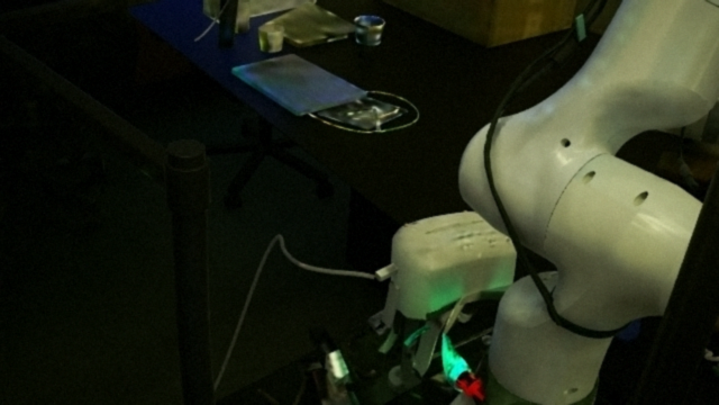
Input: Which is nearer in depth, the chair at [266, 146] or the small round container at [373, 30]?
1: the small round container
2: the chair
Output: 1
Input: Estimate the camera's range to the cup at [274, 35].
1: 2.2m
2: 10.4m
3: 4.8m
4: 22.8m
Output: 1
Input: the camera and the spot at [178, 195] more than 1m apart?
1: No
2: Yes
Output: 1
